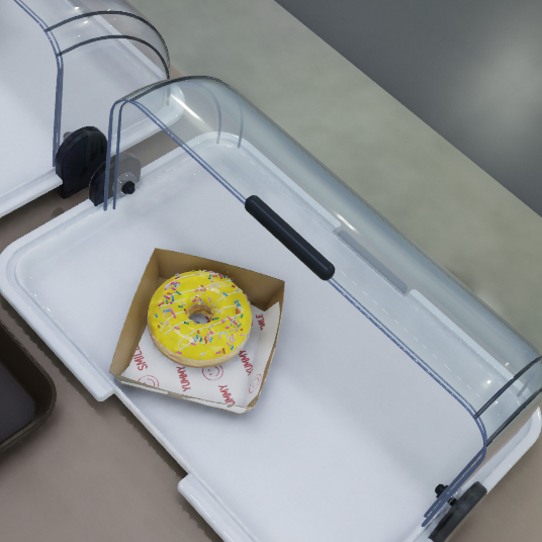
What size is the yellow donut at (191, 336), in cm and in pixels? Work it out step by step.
Actual size ~ 9.5 cm
Opposite edges: (147, 319), (251, 319)
Size in pixels = 251 - 147 = 104 px
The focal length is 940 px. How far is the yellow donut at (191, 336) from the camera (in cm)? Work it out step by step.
Distance from the camera = focal length * actual size / size in pixels = 940 * 9.5 / 104 = 85.9 cm
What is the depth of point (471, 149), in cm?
241.3
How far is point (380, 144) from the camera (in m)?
2.366
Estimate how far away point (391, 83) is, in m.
2.515
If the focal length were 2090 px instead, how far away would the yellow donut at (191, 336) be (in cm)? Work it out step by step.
Distance from the camera = focal length * actual size / size in pixels = 2090 * 9.5 / 104 = 190.9 cm
